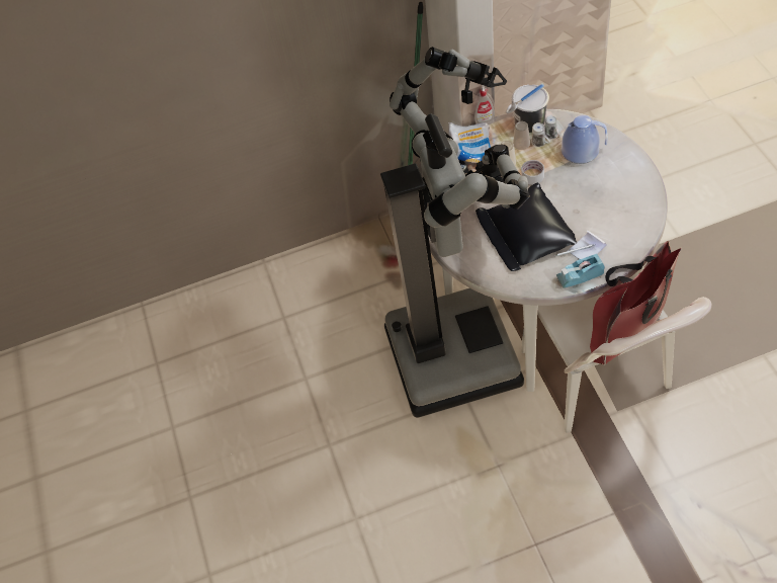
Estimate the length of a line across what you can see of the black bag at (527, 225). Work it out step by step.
True size ≈ 27.7 cm
Opposite edges: (490, 242), (558, 212)
Apparent size = √((558 - 490)² + (242 - 212)²) = 74 px
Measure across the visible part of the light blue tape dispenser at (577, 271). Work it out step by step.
True size ≈ 16.6 cm
Opposite edges: (558, 280), (602, 262)
Apparent size = √((602 - 558)² + (280 - 262)²) = 48 px
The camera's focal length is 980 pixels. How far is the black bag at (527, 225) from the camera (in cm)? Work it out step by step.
Depth = focal length × true size / apparent size = 980 × 27.7 / 74 = 366.8 cm
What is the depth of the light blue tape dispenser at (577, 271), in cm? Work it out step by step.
Depth = focal length × true size / apparent size = 980 × 16.6 / 48 = 338.9 cm
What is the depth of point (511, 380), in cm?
404.8
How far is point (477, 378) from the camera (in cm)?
398.0
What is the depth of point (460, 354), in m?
4.047
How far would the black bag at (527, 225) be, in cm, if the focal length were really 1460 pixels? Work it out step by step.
Depth = focal length × true size / apparent size = 1460 × 27.7 / 74 = 546.5 cm
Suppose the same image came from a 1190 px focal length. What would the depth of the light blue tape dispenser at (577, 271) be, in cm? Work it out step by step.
Depth = focal length × true size / apparent size = 1190 × 16.6 / 48 = 411.5 cm
